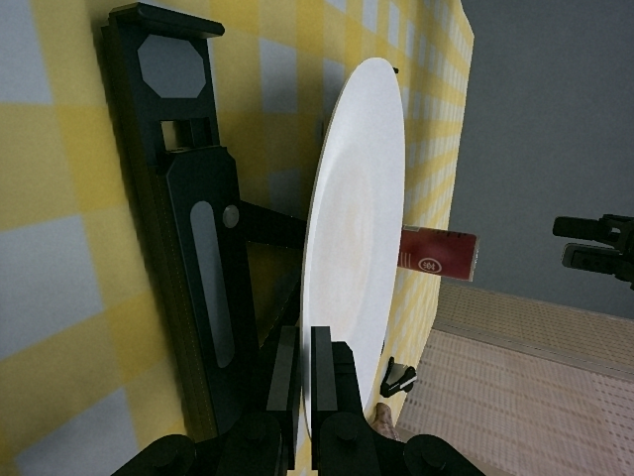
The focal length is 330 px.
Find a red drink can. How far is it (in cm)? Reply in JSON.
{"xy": [448, 254], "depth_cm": 34.3}
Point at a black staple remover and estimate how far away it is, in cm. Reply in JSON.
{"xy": [393, 382], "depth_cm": 44.2}
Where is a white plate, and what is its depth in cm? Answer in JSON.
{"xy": [368, 99], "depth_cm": 16.4}
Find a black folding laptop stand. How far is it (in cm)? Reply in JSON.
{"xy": [146, 39], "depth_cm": 8.5}
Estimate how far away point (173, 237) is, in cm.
9.6
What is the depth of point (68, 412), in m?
0.092
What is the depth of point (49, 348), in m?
0.085
